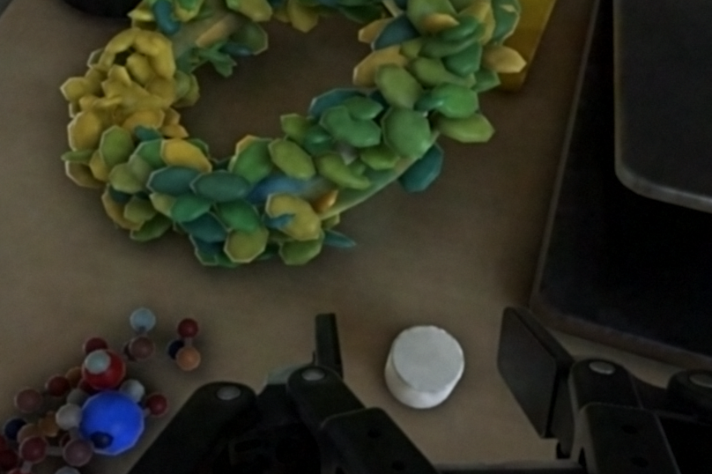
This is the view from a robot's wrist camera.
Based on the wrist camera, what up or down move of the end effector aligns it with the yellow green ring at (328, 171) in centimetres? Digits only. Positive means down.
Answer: -4.4
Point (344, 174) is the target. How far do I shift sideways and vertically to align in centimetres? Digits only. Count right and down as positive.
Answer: -2.0, -4.3
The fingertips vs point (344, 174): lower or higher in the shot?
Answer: lower
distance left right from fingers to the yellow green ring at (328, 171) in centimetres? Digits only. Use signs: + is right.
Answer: -2.6
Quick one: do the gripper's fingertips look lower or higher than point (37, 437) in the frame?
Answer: higher
